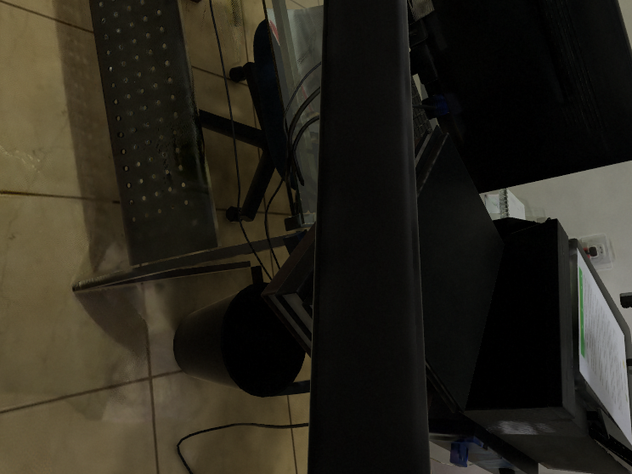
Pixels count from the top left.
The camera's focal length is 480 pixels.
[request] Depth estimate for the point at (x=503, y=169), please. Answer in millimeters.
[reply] approximately 744 mm
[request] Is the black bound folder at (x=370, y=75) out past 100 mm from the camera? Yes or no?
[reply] no
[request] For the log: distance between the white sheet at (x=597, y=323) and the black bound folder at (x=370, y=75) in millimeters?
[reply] approximately 822 mm
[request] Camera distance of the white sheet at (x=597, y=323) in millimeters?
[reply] approximately 745 mm
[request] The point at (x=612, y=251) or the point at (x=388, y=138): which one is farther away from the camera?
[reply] the point at (x=612, y=251)
